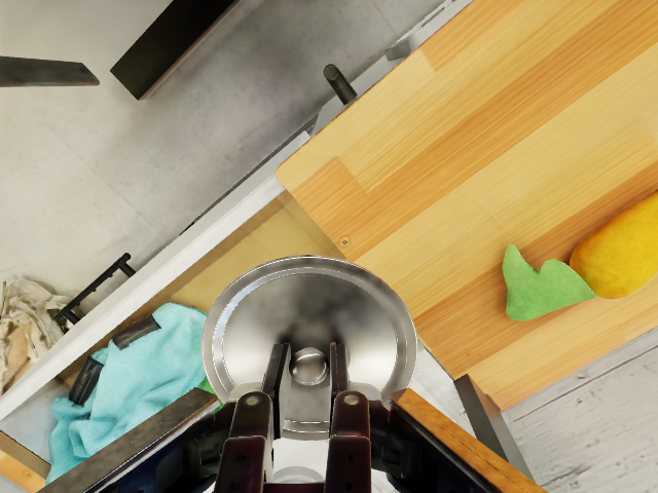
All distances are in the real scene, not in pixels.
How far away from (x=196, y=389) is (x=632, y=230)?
0.785 feet

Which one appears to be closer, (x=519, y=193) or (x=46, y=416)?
(x=519, y=193)

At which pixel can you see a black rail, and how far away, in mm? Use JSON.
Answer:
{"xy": [107, 272], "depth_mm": 719}

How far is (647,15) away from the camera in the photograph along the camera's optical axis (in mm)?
210

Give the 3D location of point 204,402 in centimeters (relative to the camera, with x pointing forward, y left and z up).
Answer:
(13.3, 4.1, -5.1)

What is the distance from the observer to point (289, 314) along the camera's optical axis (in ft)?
0.591

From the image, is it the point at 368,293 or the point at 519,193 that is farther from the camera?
the point at 519,193

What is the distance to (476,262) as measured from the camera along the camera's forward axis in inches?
10.41

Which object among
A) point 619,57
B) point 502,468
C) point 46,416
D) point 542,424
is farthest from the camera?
point 46,416

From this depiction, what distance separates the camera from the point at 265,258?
35.7 centimetres

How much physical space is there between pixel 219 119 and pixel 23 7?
14.66 inches

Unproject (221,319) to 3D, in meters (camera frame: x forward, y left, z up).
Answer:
(0.181, 0.048, -0.033)

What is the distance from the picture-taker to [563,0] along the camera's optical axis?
0.208 meters

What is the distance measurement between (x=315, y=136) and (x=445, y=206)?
90 millimetres

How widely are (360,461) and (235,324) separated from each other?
93 millimetres

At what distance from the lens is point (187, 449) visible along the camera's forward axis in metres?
0.131

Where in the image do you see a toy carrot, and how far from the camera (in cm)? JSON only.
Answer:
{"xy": [607, 249], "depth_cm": 23.4}

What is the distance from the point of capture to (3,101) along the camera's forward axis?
771 mm

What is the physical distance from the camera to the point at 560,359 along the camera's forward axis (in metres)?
0.293
